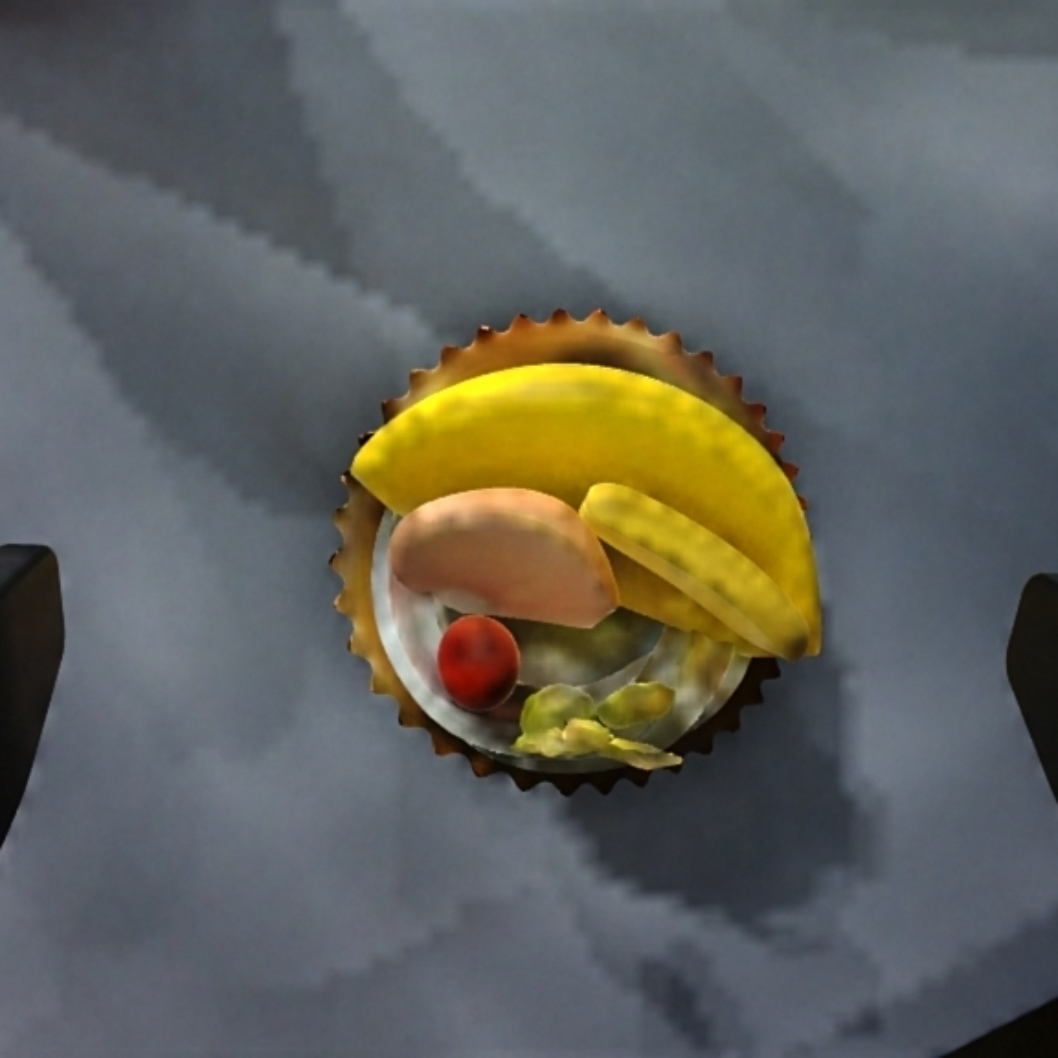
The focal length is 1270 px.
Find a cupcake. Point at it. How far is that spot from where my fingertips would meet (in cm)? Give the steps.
Where the fingertips would meet: pixel (546, 615), depth ≈ 11.5 cm
Cupcake: pixel (575, 489), depth ≈ 15.2 cm
Ahead = object depth − fingertip depth = 15.2 − 11.5 = 3.7 cm
Right of the fingertips ≈ 0.5 cm
Down from the fingertips ≈ -1.3 cm
Distance = √(ahead² + right² + down²) = √(3.7² + 0.5² + (-1.3)²) = 4.0 cm
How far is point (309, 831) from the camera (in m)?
0.213
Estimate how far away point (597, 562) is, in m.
0.148
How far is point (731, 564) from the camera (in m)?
0.146
